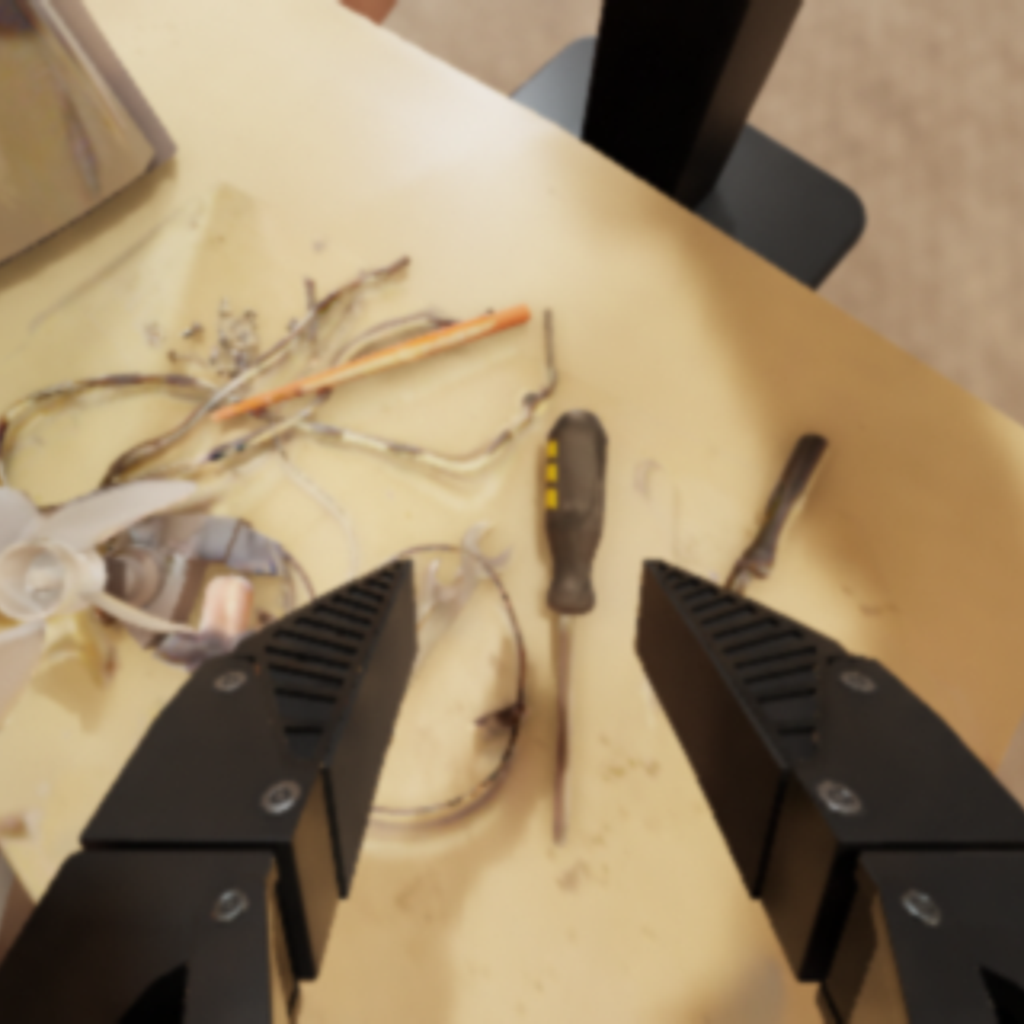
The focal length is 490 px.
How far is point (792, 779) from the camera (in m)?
0.063
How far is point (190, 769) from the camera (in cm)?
6.4
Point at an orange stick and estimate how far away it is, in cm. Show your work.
Position in the image: (408, 353)
Endpoints: (211, 416), (530, 310)
Apparent span = √((530 - 211)² + (416 - 310)²) = 336 px
True span ≈ 17.6 cm
Distance = focal length × true span / apparent span = 490 × 17.6 / 336 = 25.7 cm
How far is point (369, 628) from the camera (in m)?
0.094
